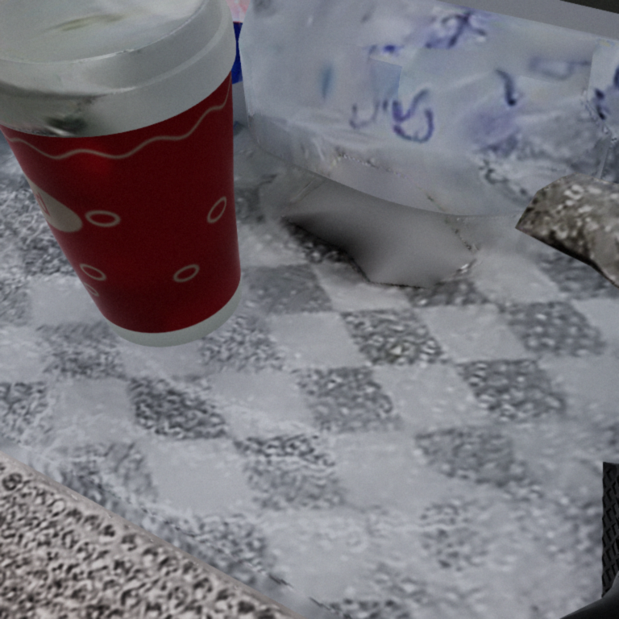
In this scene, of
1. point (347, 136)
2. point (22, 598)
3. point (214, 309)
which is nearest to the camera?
point (22, 598)

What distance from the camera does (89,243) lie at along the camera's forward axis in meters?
0.246

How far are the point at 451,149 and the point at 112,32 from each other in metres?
0.168

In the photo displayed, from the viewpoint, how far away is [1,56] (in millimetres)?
197

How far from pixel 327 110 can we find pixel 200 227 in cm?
12.0

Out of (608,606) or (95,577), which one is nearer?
(608,606)

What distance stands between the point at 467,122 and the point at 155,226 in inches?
6.12

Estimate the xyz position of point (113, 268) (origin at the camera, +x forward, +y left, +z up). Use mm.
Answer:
(254, 71, 15)

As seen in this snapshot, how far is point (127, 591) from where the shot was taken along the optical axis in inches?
7.92

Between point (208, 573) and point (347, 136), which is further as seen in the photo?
point (347, 136)

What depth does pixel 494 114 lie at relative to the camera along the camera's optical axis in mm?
315

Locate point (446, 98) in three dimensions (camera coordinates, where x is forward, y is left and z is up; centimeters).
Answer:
(31.3, -6.1, 9.4)

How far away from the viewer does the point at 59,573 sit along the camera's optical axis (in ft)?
0.675

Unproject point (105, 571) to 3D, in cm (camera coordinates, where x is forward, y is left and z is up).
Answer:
(20.5, 5.9, -7.6)

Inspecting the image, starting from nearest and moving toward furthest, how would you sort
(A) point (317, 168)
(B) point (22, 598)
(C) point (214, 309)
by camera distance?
(B) point (22, 598) → (C) point (214, 309) → (A) point (317, 168)

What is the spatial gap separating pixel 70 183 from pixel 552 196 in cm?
20.8

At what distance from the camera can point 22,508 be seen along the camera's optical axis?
220 millimetres

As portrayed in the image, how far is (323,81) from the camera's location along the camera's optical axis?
334mm

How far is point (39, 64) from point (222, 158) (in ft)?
0.226

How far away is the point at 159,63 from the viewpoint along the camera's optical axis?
19.9 cm

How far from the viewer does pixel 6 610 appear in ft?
0.653

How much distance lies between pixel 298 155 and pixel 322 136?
0.92 inches

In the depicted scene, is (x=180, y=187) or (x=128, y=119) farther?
(x=180, y=187)
